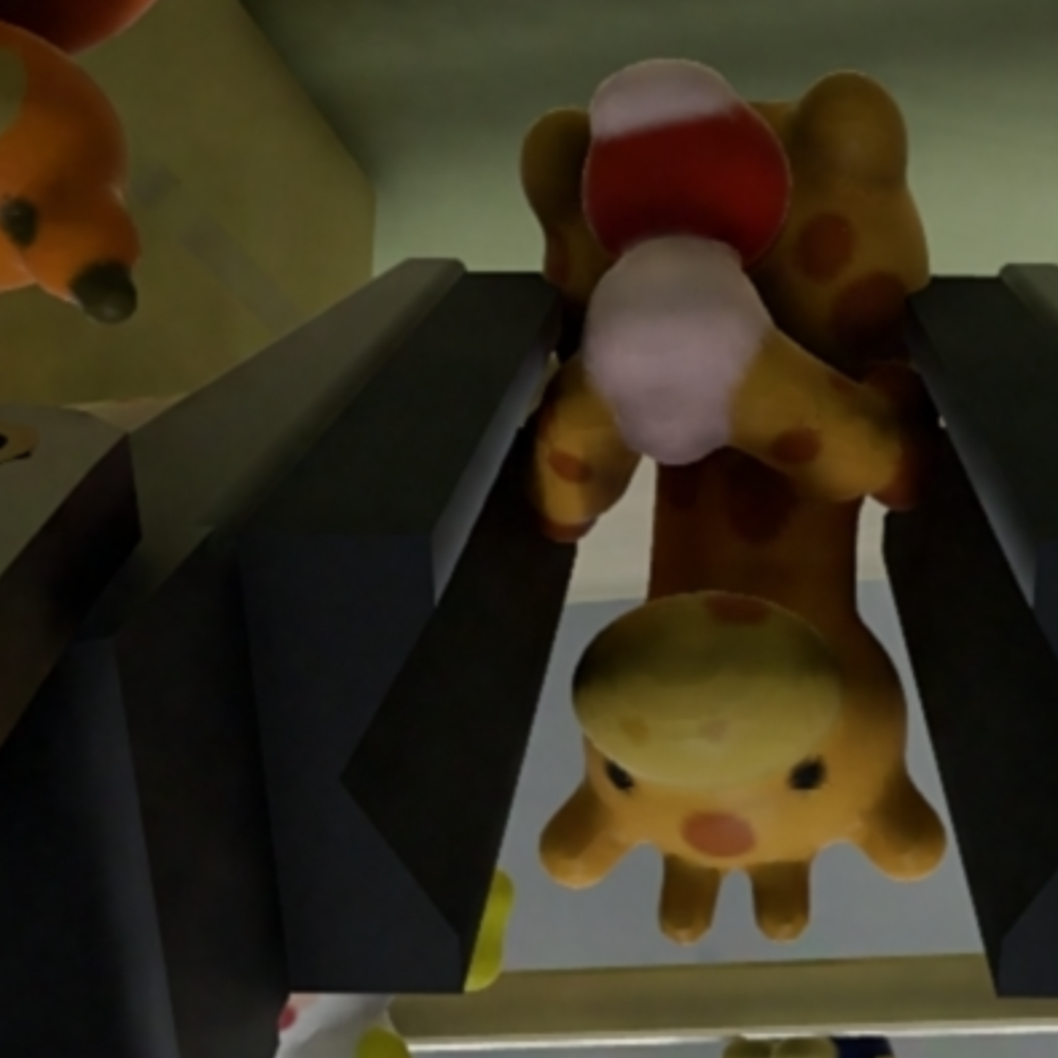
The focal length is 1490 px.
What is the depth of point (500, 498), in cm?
9.8
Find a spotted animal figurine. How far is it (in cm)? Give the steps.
Pixel: (661, 253)
Endpoints: (724, 78), (734, 869)
Size in the image = √((734 - 724)² + (869 - 78)²) = 791 px
Actual size ≈ 4.8 cm
Distance = focal length × actual size / size in the image = 1490 × 4.8 / 791 = 9.0 cm
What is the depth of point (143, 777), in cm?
4.8
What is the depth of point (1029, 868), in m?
0.07
